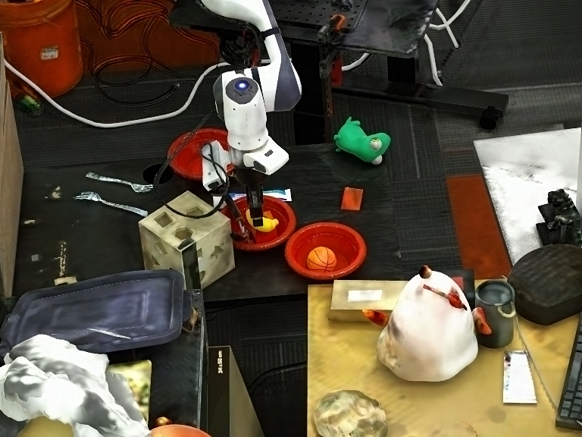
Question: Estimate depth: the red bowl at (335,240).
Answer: Estimated at 14.9 feet.

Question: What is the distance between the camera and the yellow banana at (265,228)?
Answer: Roughly 14.8 feet from the viewpoint.

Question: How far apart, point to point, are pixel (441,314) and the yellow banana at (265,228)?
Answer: Just about 1.8 feet.

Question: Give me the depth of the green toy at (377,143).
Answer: Close to 15.5 feet.

